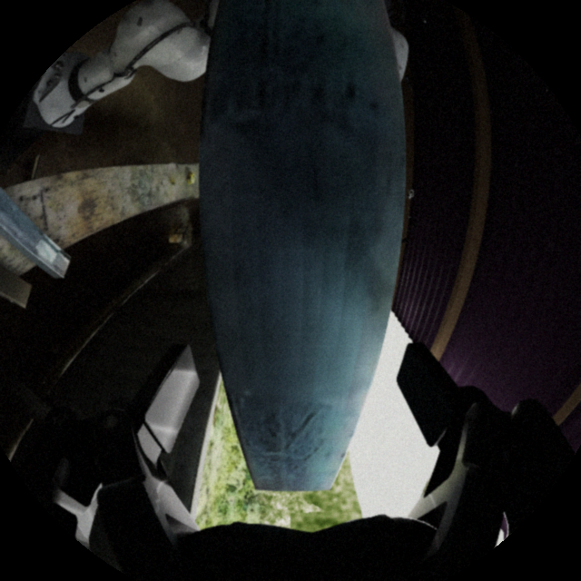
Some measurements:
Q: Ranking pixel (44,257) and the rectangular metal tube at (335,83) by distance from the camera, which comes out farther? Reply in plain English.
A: The more distant is pixel (44,257).
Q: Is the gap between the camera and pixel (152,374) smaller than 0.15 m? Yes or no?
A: yes
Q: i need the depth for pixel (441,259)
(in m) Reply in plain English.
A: 1.505 m from the camera.
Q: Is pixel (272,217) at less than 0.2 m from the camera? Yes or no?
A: yes
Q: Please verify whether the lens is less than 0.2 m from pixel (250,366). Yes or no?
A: yes
